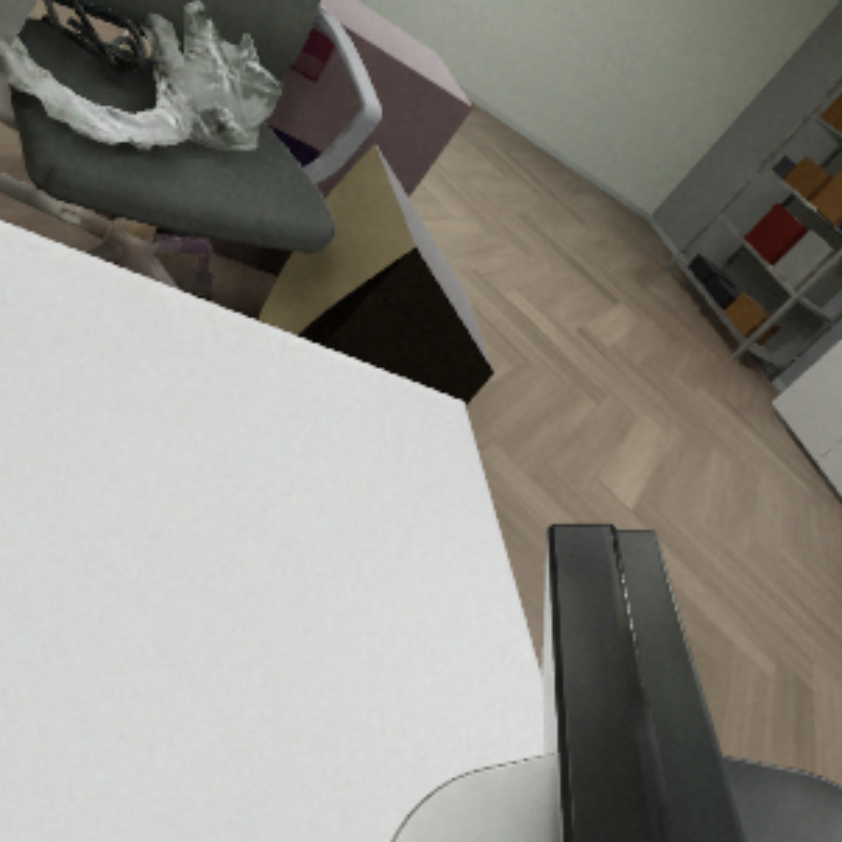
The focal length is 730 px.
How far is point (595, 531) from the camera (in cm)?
7.1
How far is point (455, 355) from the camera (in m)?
1.571
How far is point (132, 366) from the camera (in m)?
0.342
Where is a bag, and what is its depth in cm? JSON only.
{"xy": [171, 104], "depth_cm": 109.0}
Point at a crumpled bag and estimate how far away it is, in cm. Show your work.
Location: (213, 85)
Endpoints: (184, 75), (270, 75)
Apparent size = 270 − 184 = 86 px
True size ≈ 13.5 cm
Distance from the camera = focal length × true size / apparent size = 730 × 13.5 / 86 = 114.6 cm
